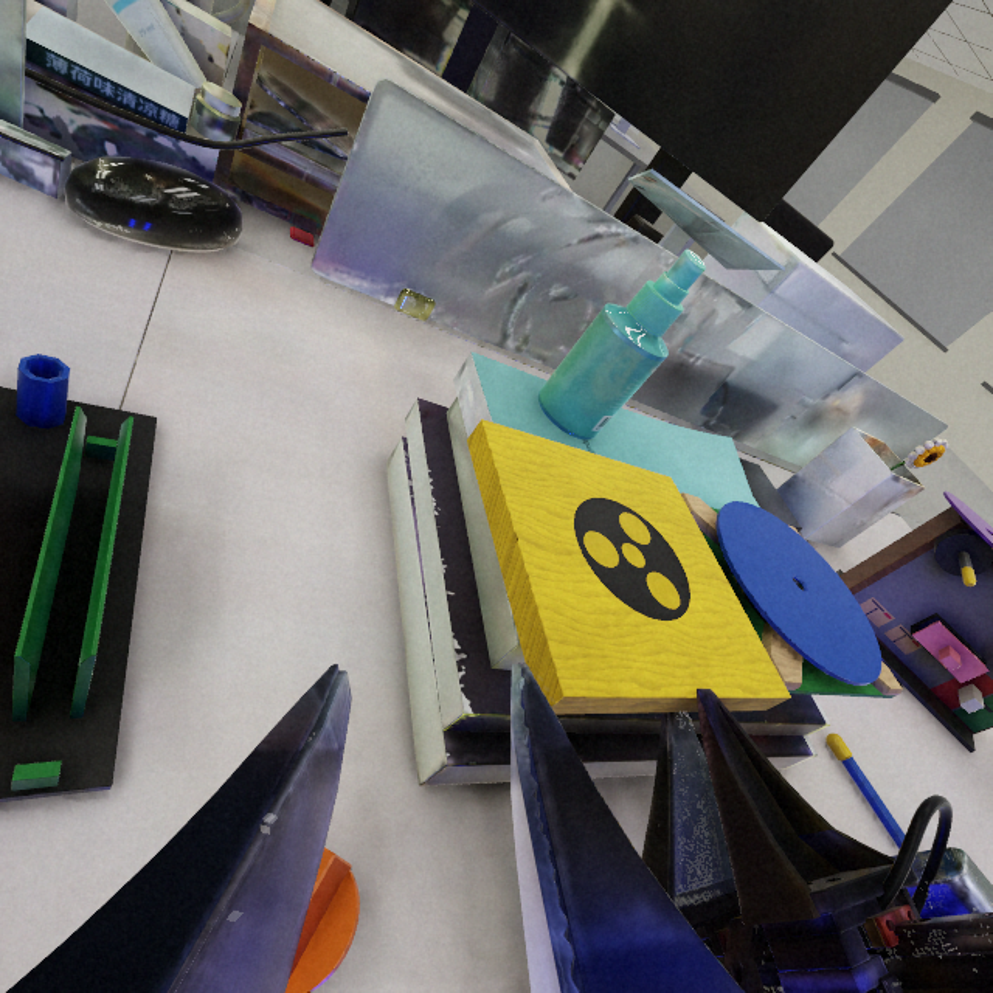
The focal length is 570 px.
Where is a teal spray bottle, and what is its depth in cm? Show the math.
Position in the image: (577, 411)
Edge pixels: (553, 423), (700, 259)
Size in pixels = √((700 - 553)² + (423 - 259)²) = 220 px
Physical size ≈ 11.9 cm
Depth = focal length × physical size / size in pixels = 570 × 11.9 / 220 = 30.8 cm
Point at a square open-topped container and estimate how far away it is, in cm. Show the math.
Position in the image: (838, 497)
Edge pixels: (816, 454), (874, 524)
Size in pixels = √((874 - 816)² + (524 - 454)²) = 91 px
Physical size ≈ 11.9 cm
Depth = focal length × physical size / size in pixels = 570 × 11.9 / 91 = 74.5 cm
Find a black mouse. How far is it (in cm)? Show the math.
Position in the image: (163, 193)
Edge pixels: (144, 245), (165, 163)
Size in pixels = √((165 - 144)² + (245 - 163)²) = 85 px
Physical size ≈ 6.0 cm
Depth = focal length × physical size / size in pixels = 570 × 6.0 / 85 = 40.2 cm
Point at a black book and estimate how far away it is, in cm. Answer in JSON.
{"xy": [438, 517], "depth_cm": 31.5}
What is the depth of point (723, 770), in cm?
20.3
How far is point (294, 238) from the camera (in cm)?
52.4
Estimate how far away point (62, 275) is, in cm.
35.1
